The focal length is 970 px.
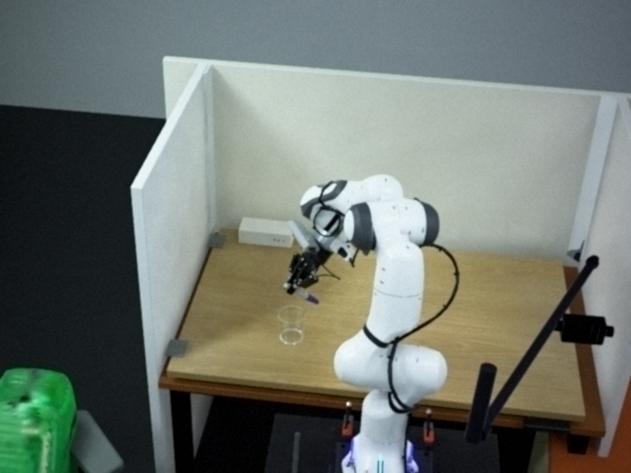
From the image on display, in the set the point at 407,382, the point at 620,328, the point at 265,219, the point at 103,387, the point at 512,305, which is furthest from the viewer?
the point at 103,387

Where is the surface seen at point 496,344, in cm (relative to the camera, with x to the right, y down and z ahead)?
(53.5, 31.9, 285.9)

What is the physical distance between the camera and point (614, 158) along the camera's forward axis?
113.69 inches

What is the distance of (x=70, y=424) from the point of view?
2.57m

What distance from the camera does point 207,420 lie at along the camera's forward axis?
141.64 inches

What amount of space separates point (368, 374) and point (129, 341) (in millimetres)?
1992

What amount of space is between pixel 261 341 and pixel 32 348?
4.767ft

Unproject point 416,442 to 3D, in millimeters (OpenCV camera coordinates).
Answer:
(262, 536, 2519)

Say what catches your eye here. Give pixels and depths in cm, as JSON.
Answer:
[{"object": "white box", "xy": [264, 237], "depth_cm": 322.8}, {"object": "glass cup", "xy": [288, 317], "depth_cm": 285.8}]

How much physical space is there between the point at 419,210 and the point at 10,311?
97.52 inches

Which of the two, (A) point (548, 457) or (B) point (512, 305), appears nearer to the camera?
(A) point (548, 457)

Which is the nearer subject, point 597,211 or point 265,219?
point 597,211

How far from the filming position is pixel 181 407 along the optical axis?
2.83 m

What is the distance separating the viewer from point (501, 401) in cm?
206.2

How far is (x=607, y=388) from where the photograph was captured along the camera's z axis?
2.69 metres

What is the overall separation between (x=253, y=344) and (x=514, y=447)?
123.6 centimetres

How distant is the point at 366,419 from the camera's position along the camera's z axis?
227.2cm

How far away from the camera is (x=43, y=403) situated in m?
2.51
